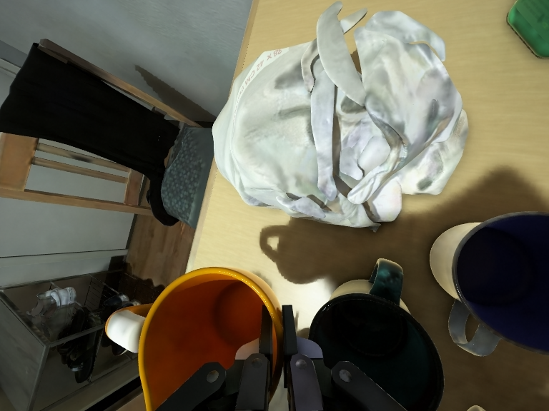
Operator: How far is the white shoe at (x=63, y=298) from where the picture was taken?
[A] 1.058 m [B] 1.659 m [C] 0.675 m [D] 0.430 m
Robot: A
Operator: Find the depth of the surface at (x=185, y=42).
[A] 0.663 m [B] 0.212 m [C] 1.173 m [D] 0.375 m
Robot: A
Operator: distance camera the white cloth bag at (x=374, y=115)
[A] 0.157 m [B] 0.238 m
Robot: A
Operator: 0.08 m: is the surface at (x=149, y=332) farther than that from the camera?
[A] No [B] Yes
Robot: B
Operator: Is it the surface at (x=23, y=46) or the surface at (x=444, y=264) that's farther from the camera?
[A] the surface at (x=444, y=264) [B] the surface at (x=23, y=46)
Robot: B
